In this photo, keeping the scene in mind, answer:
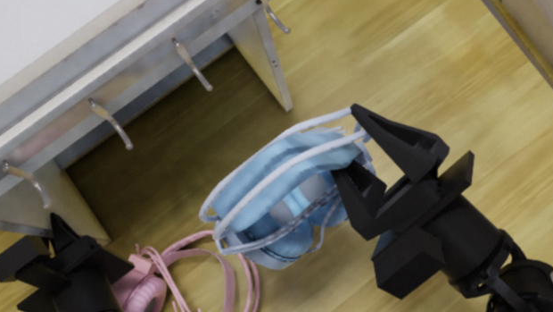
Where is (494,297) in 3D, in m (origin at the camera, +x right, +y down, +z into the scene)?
(0.176, 0.113, 0.439)

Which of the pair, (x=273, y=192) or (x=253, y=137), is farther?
(x=253, y=137)

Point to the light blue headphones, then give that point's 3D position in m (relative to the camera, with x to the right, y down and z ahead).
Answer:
[250, 205], at (-0.021, 0.039, 0.449)

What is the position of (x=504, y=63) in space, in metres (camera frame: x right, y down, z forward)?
(0.319, -0.128, 0.773)

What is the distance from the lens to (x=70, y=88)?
0.427 metres

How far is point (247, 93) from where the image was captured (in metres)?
0.806

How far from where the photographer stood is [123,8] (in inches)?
15.90

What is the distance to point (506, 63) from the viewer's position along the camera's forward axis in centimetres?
77.3

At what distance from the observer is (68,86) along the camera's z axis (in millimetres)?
430

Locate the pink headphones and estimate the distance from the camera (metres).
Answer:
[134,299], 0.672 metres

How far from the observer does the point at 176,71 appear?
80.4 centimetres

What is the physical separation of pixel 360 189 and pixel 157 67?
0.198 meters

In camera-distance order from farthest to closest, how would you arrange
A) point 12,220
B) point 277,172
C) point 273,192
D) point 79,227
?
point 79,227
point 12,220
point 273,192
point 277,172

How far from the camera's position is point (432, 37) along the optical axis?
793 mm

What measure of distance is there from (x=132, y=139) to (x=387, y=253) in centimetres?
52.3

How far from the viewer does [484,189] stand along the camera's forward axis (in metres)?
0.737

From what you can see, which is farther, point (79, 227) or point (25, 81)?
point (79, 227)

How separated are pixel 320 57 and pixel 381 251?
0.426 meters

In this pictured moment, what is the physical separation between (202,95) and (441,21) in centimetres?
35.9
